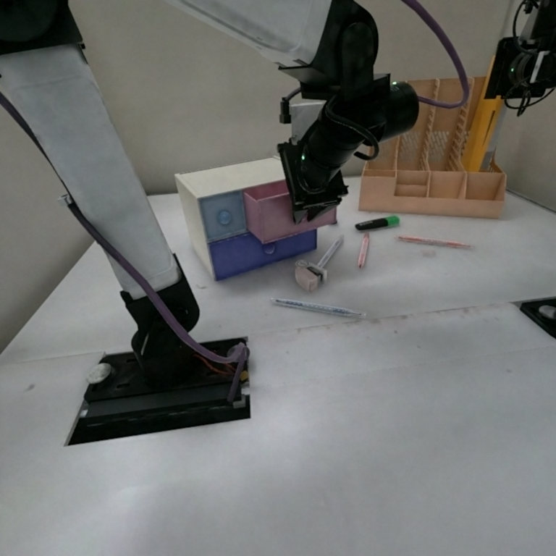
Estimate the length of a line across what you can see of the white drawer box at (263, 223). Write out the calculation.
Actual size ~ 23.0 cm
Edge pixels: (248, 160), (273, 263)
Apparent size = sqrt((273 - 248)**2 + (263 - 160)**2) = 106 px
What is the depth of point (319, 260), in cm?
61.6
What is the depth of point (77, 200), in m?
0.243
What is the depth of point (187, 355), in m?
0.375
